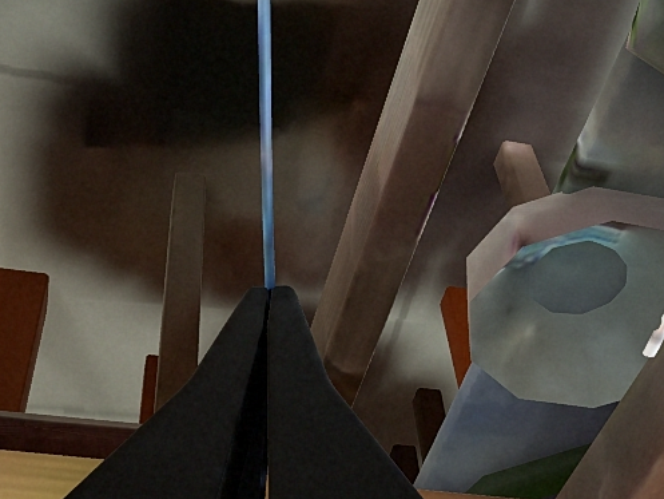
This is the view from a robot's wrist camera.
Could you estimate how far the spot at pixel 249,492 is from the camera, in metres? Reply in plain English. About 0.139 metres from the camera.
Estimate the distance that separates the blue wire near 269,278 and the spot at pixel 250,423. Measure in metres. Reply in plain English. Estimated: 0.030 metres.
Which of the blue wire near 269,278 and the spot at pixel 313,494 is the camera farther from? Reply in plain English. It would be the blue wire near 269,278.
